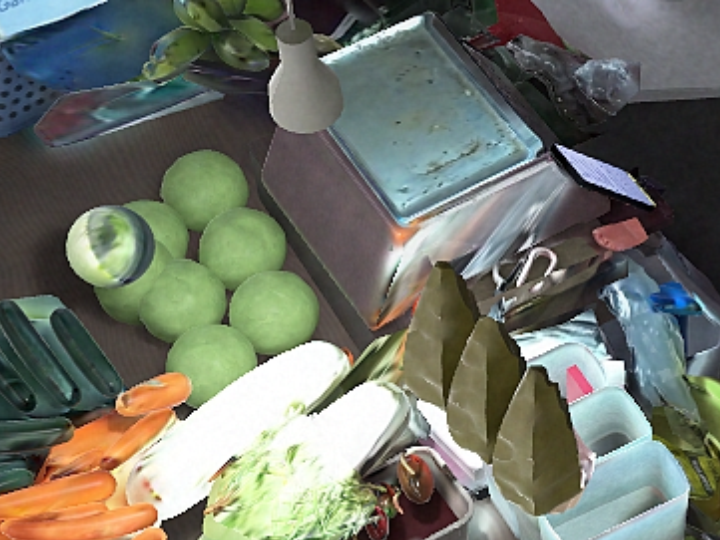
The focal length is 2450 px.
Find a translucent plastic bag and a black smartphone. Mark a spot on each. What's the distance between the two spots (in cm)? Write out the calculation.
Translucent plastic bag: at (645, 323), depth: about 298.0 cm
Black smartphone: at (593, 180), depth: about 291.0 cm
Gap in the image plane: about 17.8 cm
Depth gap = 298.0 - 291.0 = 7.0 cm
Distance = sqrt(gap in the image plane^2 + depth gap^2) = sqrt(17.8^2 + 7.0^2) = 19.1 cm
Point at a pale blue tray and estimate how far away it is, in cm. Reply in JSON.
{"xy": [417, 162], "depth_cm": 283.3}
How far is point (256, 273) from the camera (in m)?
3.02
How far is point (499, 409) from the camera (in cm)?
210.5
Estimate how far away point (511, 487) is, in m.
2.13
